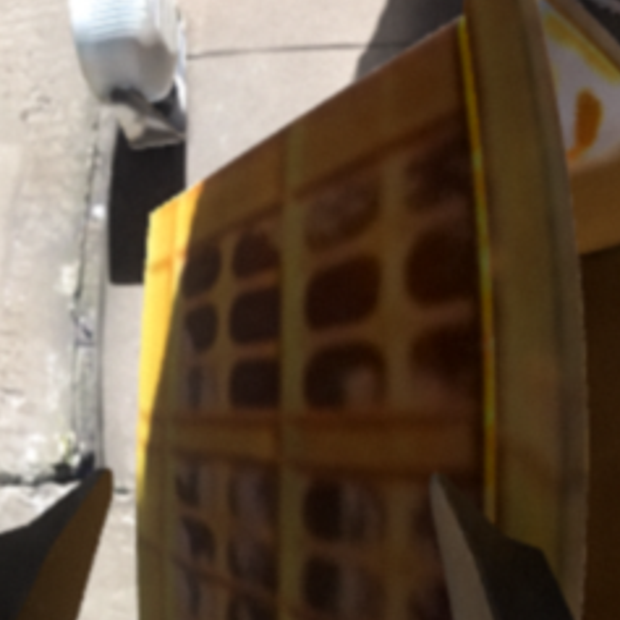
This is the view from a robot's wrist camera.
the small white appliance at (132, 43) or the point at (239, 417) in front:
point at (239, 417)
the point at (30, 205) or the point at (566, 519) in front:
point at (566, 519)
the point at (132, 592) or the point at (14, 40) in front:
point at (132, 592)
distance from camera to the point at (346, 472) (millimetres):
204
